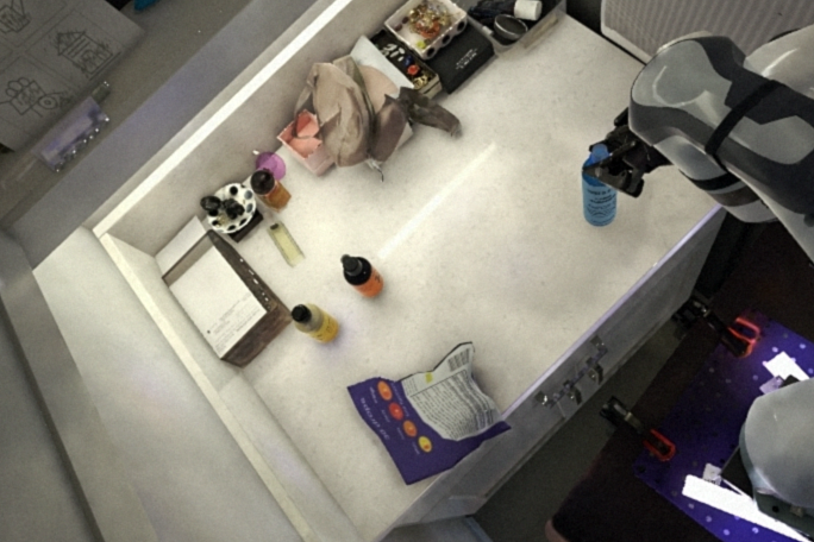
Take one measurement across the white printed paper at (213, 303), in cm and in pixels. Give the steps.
Actual size: about 10.6 cm
Edge pixels: (192, 320), (242, 281)
Size in pixels = sqrt((242 - 192)^2 + (320 - 281)^2) = 63 px
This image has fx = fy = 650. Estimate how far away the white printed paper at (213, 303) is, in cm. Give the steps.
Depth = focal length * actual size / size in pixels = 650 * 10.6 / 63 = 109.4 cm
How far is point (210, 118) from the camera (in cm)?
109.3
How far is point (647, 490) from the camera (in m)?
0.931
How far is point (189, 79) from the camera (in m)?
0.627
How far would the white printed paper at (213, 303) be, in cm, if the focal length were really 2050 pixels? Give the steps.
Depth = focal length * actual size / size in pixels = 2050 * 10.6 / 63 = 344.9 cm
